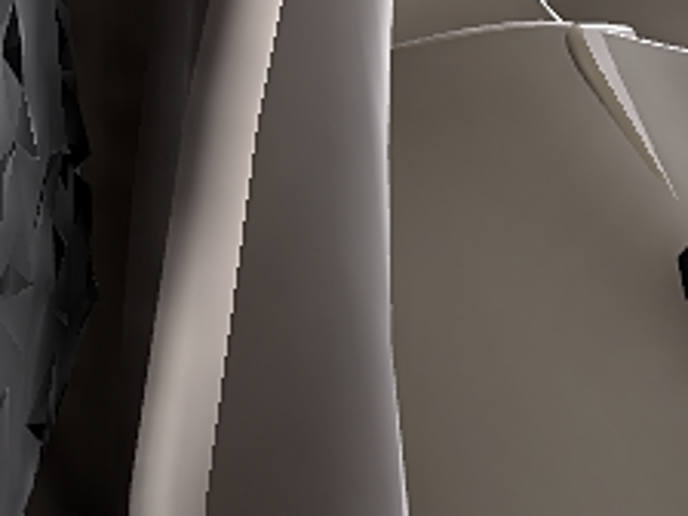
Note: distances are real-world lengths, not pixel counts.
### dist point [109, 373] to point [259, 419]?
Roughly 12.6 centimetres.

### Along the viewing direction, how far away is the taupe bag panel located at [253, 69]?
Roughly 7.3 centimetres.

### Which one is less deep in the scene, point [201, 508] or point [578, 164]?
Point [201, 508].

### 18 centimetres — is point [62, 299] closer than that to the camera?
Yep.

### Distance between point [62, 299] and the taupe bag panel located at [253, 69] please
Roughly 2.1 centimetres.

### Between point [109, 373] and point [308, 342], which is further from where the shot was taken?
Point [109, 373].

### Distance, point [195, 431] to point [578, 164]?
Roughly 15.5 centimetres.

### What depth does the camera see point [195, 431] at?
Roughly 7.0 centimetres.

